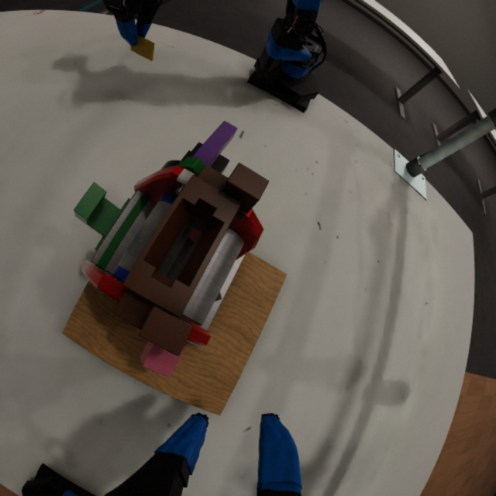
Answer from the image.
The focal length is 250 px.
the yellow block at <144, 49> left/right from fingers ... 126 mm to the left
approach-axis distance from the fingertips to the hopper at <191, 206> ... 13 mm
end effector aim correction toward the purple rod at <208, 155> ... 16 mm to the left / 134 mm up
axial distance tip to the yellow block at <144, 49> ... 160 mm
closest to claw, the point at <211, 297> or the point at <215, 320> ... the point at <211, 297>
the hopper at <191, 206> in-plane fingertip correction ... 19 mm to the left / 104 mm up
